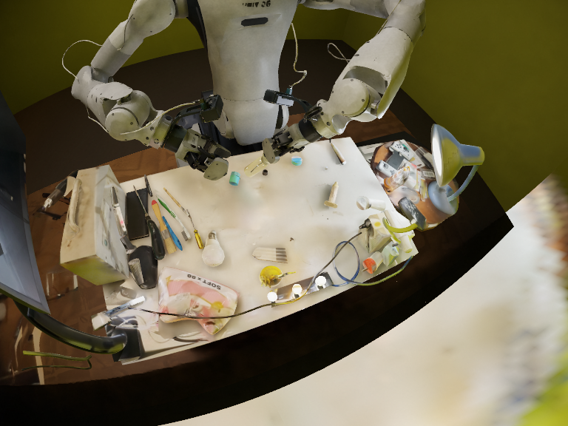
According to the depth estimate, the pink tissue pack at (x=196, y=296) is 19.8 inches from the camera.
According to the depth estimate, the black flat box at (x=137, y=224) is 24.5 inches from the camera.
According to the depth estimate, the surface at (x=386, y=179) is 31.3 inches from the camera.
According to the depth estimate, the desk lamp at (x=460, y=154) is 23.5 inches from the camera.
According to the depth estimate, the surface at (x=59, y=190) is 17.6 inches from the camera.
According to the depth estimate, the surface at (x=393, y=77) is 15.9 inches from the camera.
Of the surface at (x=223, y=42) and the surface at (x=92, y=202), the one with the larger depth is the surface at (x=223, y=42).
